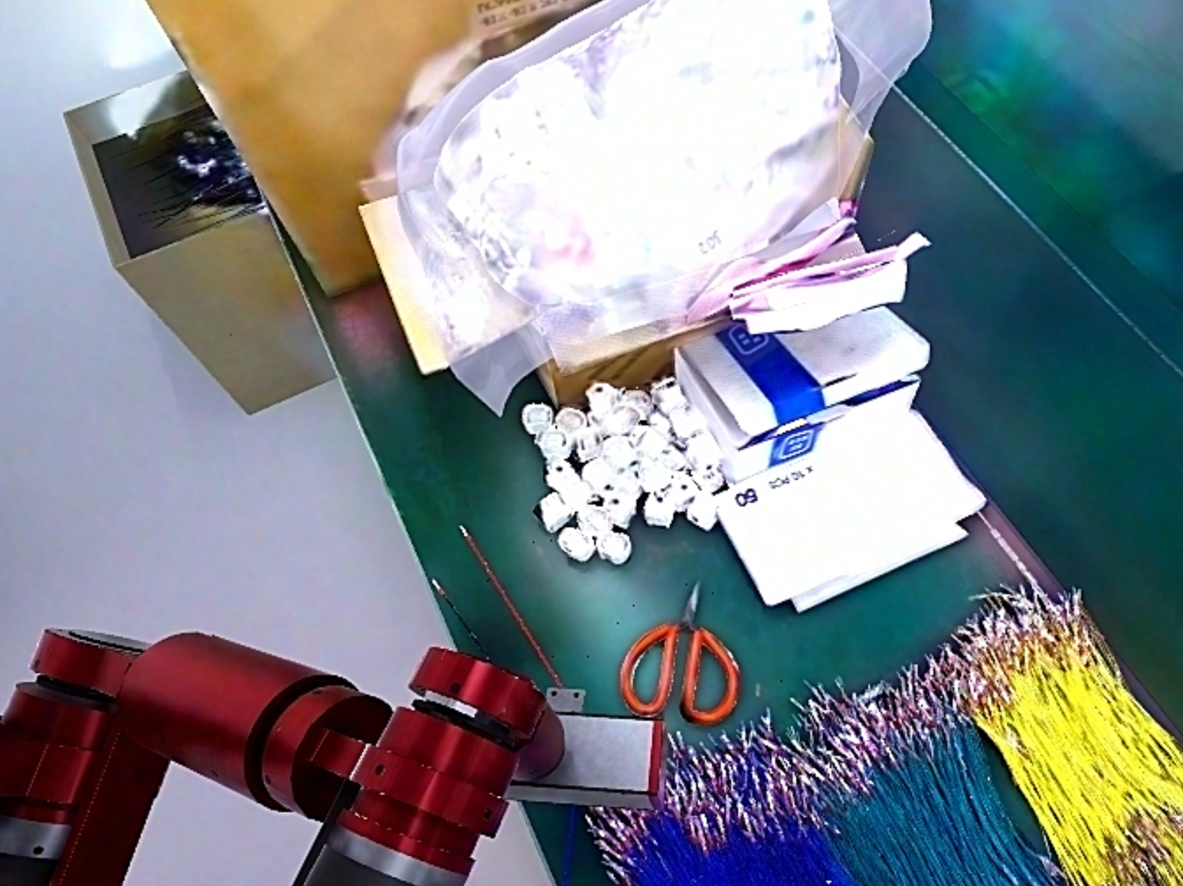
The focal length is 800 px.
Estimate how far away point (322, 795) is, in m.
0.348
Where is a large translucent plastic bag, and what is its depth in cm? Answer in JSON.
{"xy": [693, 139], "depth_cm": 59.4}
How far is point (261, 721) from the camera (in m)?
0.350
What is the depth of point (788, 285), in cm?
56.6
